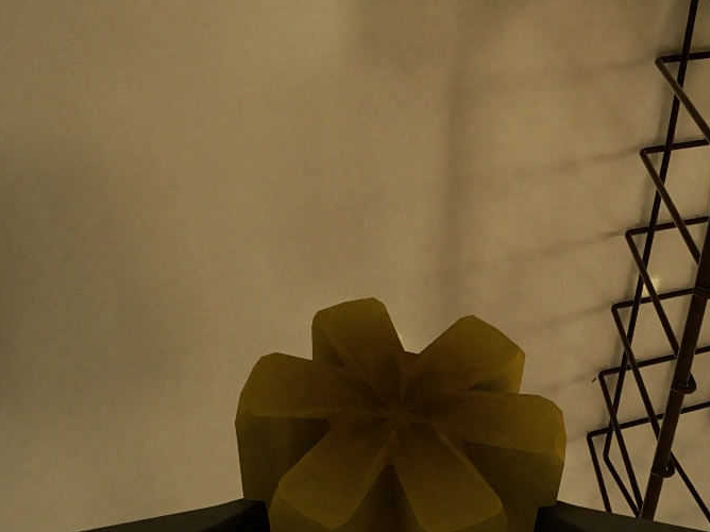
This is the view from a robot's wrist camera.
Question: Depth estimate for point [202, 33], please. Reply in plain English.
Answer: Close to 0.251 m.

Question: Estimate depth: point [197, 291]. Reply in plain English.
Answer: Maybe 0.290 m.

Question: Give the depth of point [187, 527] relative to the camera. Reply in plain English.
Answer: 0.134 m or so.

Question: Depth of point [596, 323] minus depth of point [521, 79]? Reply in plain English.
Answer: My estimate is 0.065 m.

